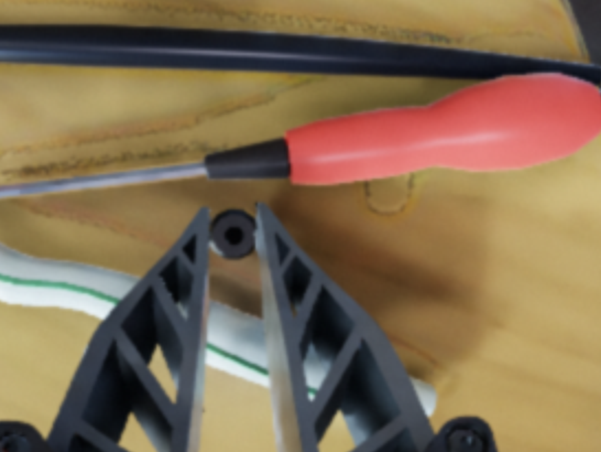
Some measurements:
What's the camera depth reading for the red screwdriver at [357, 146], in inches? A rough figure will do. Return JSON.
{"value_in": 5}
Determine whether the spot at pixel [69, 27] or the spot at pixel [525, 14] is closer to the camera. Return JSON.
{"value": "spot at pixel [69, 27]"}
Estimate how far from the lens the spot at pixel [333, 128] is. (in inches) A rough figure will do. Return JSON.
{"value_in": 5}
